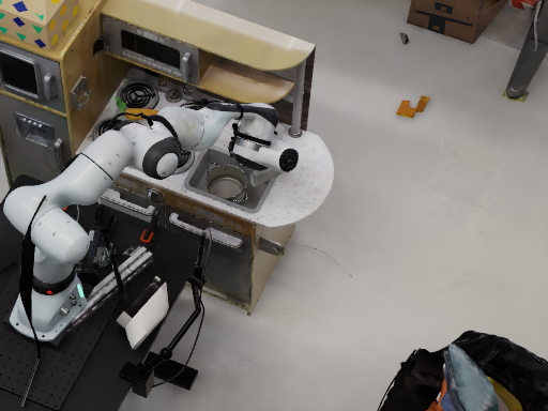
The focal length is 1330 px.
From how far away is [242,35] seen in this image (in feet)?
12.718

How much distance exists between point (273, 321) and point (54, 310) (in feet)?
3.690

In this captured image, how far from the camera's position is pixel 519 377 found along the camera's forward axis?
398.3 cm

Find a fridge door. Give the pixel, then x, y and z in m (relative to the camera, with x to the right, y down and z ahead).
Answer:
(46, 86), at (-0.658, -0.345, 3.850)

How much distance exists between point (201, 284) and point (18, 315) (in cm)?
50.6

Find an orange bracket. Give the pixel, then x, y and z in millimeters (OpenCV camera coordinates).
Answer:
[405, 104], at (493, -380, 5005)

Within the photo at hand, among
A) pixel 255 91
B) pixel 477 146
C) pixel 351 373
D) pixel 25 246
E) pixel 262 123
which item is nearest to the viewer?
pixel 25 246

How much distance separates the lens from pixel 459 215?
15.595 ft

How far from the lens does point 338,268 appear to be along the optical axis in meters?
4.607

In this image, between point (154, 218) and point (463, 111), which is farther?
point (463, 111)

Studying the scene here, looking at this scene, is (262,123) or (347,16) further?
(347,16)

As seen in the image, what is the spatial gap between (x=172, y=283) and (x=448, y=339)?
1168 millimetres

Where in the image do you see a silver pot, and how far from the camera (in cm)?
(221, 185), 416.8 cm

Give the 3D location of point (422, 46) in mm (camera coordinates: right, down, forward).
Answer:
(578, -620, 5193)

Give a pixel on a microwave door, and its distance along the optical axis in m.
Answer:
[160, 50], 3.951 m

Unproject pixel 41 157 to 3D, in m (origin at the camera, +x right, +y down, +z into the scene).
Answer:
(-0.743, -0.152, 4.249)

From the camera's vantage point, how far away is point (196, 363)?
4376 millimetres

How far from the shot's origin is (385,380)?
437.3cm

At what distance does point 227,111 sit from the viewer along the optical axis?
141.60 inches

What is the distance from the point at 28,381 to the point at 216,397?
0.929 meters

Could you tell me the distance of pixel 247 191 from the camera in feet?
13.653
